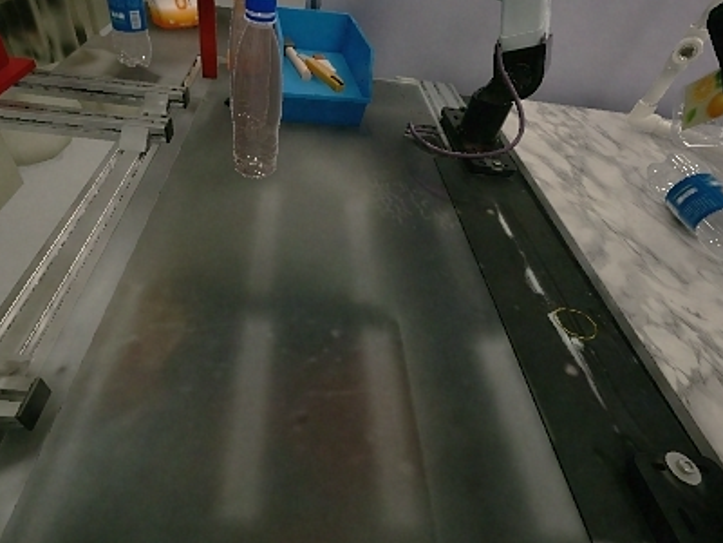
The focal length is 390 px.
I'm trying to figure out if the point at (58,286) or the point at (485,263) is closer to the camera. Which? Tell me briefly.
the point at (58,286)
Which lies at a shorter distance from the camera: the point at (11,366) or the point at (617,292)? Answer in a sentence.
Pretty sure it's the point at (11,366).
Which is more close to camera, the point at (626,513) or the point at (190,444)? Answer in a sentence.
That would be the point at (190,444).
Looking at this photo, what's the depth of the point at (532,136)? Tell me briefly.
78.4 centimetres.
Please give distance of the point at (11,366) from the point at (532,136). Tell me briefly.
83.6 centimetres
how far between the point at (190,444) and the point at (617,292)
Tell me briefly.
Straight line: 48.8 centimetres.
